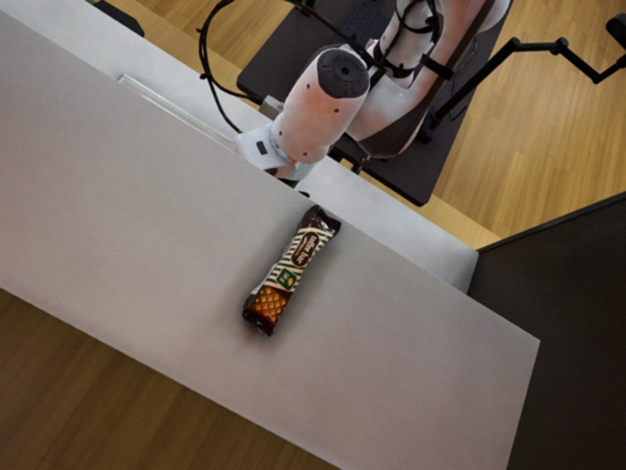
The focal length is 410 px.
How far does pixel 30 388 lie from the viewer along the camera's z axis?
1414mm

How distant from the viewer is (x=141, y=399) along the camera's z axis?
150.7 centimetres

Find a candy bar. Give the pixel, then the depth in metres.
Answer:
(261,299), 0.352 metres

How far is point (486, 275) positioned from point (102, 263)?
0.918m

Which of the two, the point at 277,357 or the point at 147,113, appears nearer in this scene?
the point at 277,357

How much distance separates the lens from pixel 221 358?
0.354m

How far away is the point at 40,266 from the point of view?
33.4cm

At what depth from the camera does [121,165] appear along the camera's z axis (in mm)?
373

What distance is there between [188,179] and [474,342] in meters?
0.334

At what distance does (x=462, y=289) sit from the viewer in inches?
41.64

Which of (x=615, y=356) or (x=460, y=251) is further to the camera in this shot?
(x=460, y=251)

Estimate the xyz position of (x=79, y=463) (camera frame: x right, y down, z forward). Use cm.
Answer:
(-79.9, 78.0, 139.3)

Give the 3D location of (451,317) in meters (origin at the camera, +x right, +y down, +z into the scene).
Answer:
(0.145, 0.087, 0.427)

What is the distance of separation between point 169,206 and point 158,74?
2.427 ft

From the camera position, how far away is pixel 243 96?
0.653 metres

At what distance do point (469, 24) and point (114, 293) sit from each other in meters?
0.498

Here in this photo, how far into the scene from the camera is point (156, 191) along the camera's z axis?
1.233ft

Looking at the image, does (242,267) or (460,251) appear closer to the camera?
(242,267)
